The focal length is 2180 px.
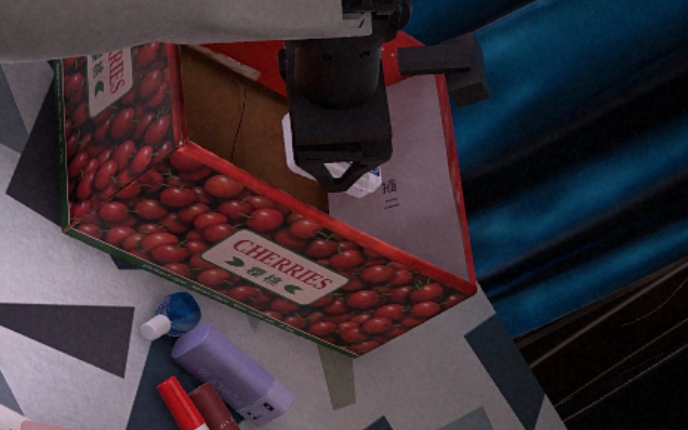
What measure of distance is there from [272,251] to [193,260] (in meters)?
0.054

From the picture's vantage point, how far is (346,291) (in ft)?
5.061

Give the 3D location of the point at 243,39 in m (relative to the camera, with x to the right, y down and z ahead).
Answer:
(-0.059, -0.104, 1.287)

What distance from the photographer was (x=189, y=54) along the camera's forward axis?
1641mm

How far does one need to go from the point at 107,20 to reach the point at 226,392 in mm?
378

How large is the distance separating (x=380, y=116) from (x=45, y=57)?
338mm

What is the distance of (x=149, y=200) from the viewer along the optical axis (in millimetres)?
1425

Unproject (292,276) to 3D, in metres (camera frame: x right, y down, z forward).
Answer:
(-0.036, 0.043, 1.517)

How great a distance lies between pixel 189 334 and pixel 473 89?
10.01 inches

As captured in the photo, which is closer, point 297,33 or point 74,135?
point 297,33

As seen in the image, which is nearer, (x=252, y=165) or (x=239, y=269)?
(x=239, y=269)

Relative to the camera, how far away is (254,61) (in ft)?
5.409

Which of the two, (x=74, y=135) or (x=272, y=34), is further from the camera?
(x=74, y=135)

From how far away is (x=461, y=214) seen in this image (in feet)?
5.254

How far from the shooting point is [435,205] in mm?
1619

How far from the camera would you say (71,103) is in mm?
1487

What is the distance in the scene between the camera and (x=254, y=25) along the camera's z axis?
1.261m
